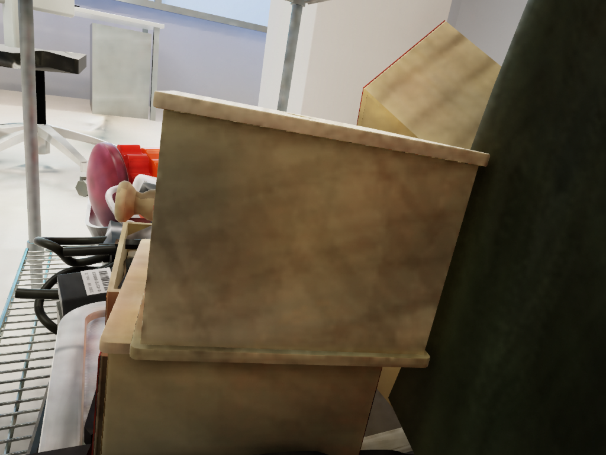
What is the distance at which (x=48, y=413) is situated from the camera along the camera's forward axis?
0.905ft

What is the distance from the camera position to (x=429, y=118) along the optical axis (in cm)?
32.1

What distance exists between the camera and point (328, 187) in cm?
18.7

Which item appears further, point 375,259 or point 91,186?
point 91,186

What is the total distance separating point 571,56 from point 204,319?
0.605 feet

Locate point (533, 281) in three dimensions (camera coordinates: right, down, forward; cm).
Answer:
(9.2, 2.2, 17.2)

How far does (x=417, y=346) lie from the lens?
224mm

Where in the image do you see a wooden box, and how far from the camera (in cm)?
(367, 274), 20.4 cm

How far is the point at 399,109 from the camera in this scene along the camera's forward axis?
32.4cm

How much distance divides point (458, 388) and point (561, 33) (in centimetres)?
16.4

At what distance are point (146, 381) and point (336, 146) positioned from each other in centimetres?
14.3

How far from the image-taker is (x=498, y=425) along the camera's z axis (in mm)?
182

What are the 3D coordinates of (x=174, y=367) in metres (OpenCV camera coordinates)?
(-0.062, 0.068, 0.210)

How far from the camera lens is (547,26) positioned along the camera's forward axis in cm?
18.0

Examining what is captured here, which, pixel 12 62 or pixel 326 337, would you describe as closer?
pixel 326 337

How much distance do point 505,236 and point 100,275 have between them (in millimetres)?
523

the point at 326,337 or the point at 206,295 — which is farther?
the point at 326,337

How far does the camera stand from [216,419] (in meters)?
0.22
